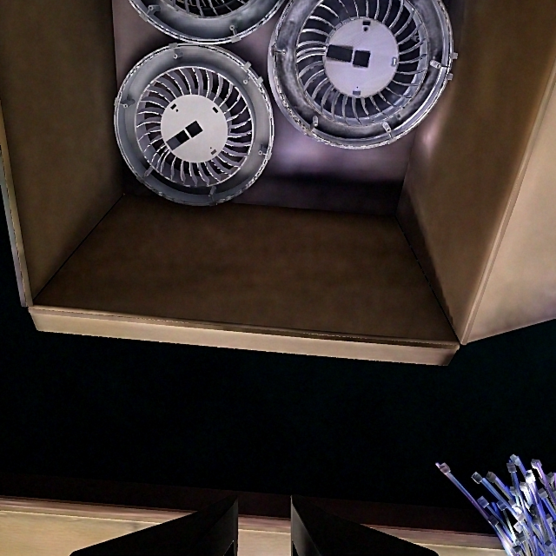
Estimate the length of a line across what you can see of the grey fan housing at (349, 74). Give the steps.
Actual span ~ 16.5 cm
Edges: (273, 74), (452, 74)
Span in the image = 452 - 273 = 179 px
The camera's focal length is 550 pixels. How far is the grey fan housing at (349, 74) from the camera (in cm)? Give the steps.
Distance from the camera = focal length * actual span / span in the image = 550 * 16.5 / 179 = 50.7 cm
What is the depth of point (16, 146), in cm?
36.4
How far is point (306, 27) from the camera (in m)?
0.55
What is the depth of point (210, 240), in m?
0.53
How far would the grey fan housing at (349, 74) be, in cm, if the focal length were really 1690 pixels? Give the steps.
Distance from the camera = focal length * actual span / span in the image = 1690 * 16.5 / 179 = 155.8 cm
